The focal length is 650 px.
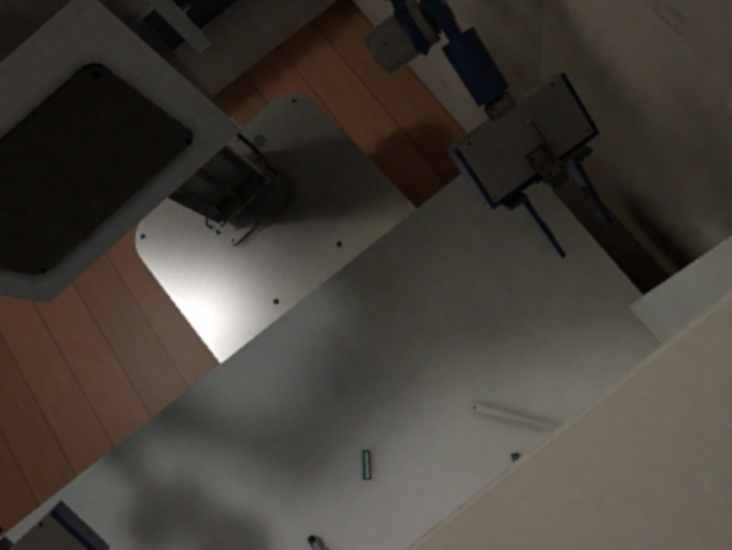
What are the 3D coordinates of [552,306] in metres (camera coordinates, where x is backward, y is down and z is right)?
(-0.888, 0.044, 0.260)

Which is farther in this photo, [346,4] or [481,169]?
[346,4]

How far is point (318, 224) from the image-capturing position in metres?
1.386

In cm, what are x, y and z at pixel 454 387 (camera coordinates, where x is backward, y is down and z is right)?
(-90.3, 15.5, 12.4)

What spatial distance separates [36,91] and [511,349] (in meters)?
0.642

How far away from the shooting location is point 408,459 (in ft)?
2.963

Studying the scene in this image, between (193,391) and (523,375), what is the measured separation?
48.1cm

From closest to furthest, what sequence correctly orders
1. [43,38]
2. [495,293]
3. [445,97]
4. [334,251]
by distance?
[43,38] → [495,293] → [334,251] → [445,97]

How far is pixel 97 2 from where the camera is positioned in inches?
18.59

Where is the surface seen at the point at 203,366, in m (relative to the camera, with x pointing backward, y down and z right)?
(-1.788, 0.242, -0.428)

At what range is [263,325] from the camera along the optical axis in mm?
1379

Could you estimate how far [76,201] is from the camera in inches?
24.53

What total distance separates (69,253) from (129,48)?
25.1 centimetres

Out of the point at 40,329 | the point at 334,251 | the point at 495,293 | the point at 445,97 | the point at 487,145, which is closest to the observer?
the point at 487,145

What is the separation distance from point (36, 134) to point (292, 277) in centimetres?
86.6

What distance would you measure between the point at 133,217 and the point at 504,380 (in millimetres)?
515

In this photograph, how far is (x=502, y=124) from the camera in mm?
707

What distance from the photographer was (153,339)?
183.5cm

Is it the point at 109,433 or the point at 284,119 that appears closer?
the point at 284,119

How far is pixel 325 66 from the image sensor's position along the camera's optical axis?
1.851m

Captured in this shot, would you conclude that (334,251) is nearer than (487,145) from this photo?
No

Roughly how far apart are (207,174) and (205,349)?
2.315 ft

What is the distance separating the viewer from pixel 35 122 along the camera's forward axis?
519 millimetres
